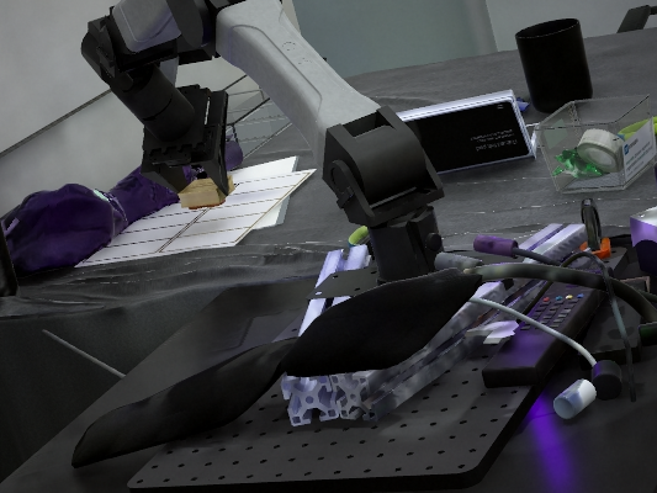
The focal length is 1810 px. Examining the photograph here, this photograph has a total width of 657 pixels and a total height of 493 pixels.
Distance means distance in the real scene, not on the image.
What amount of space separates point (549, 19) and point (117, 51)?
2.120m

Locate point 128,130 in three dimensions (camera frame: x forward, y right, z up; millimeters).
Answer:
(2572, -284, 165)

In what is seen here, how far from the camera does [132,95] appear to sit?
2021mm

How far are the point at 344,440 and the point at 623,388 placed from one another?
22.2cm

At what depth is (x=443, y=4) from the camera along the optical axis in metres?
4.046

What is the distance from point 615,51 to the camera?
8.353ft

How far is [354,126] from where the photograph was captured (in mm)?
1632

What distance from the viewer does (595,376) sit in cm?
140.6

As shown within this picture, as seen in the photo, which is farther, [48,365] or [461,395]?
[48,365]

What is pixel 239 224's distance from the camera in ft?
7.078

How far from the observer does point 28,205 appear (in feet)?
7.096

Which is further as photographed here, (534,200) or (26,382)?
(26,382)

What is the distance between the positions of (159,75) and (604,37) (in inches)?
33.87

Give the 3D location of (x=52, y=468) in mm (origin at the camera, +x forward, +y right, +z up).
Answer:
(1566, -239, -193)

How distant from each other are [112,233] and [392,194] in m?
0.683

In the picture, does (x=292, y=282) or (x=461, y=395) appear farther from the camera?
(x=292, y=282)

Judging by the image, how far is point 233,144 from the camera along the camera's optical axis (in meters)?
2.435
